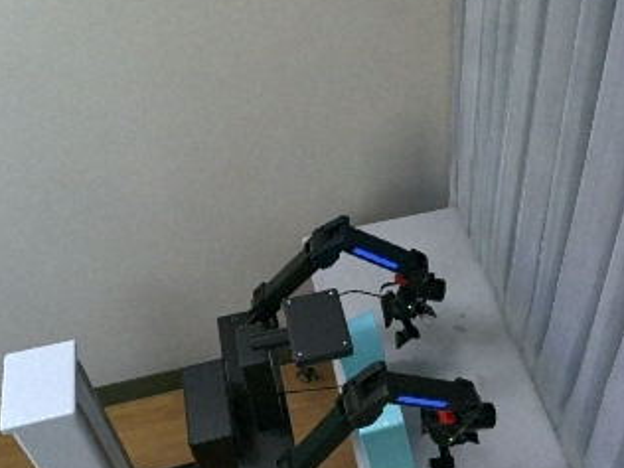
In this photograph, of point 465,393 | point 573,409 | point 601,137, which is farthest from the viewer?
point 573,409

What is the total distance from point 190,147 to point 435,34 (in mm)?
746

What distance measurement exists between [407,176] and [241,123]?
1.880ft

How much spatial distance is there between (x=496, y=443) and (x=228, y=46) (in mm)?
1219

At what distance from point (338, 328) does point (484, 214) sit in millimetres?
666

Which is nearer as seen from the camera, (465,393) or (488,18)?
(465,393)

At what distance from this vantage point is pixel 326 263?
6.530 feet

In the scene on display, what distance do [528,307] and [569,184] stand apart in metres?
0.556

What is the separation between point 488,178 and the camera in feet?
7.177

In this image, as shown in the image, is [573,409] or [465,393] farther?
[573,409]

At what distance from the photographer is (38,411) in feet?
5.867

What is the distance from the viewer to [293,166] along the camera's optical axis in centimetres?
247.4

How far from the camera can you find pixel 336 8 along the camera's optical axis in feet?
6.932

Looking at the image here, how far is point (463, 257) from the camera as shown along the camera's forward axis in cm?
248.6

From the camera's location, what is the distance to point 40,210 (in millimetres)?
2424

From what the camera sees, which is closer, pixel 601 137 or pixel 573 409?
pixel 601 137

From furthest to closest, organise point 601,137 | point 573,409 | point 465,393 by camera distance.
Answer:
point 573,409 → point 465,393 → point 601,137

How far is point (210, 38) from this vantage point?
2117 mm

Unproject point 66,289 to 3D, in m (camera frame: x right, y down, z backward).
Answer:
(-0.740, 0.167, -2.668)

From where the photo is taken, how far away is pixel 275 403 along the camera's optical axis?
1974 millimetres

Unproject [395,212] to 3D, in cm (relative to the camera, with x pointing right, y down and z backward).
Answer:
(27.7, -7.1, -269.7)

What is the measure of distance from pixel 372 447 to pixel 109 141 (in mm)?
1069

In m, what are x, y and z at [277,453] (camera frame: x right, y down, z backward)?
(-0.077, 0.520, -2.008)
